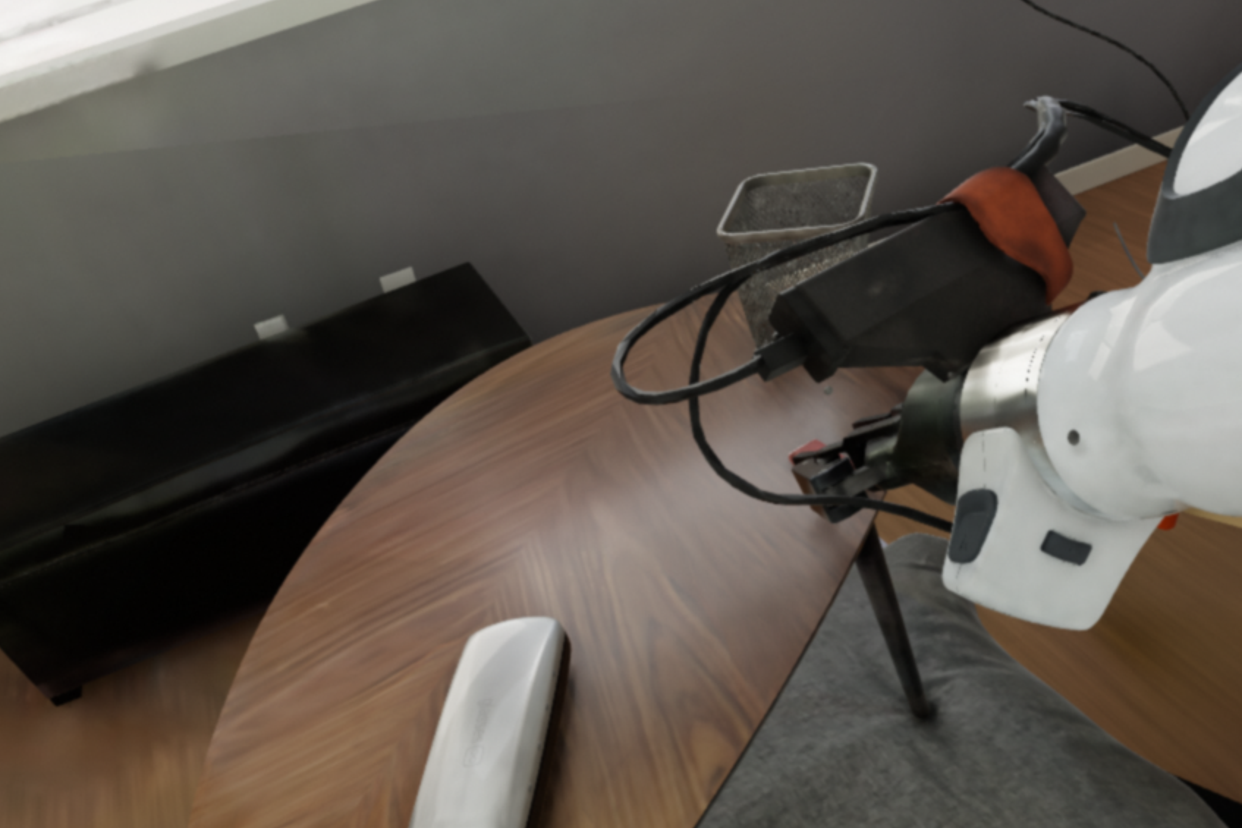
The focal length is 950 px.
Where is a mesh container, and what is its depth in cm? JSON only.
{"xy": [870, 172], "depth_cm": 67.6}
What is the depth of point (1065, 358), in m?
0.348
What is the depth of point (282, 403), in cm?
192.1
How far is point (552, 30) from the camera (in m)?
2.027
